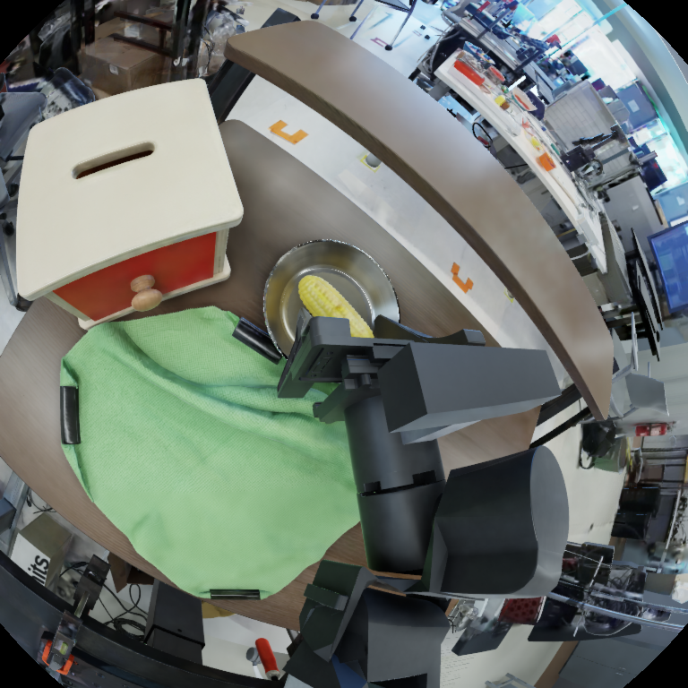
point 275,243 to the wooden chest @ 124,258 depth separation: 15.0 cm.
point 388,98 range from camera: 21.6 cm.
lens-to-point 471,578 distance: 9.2 cm.
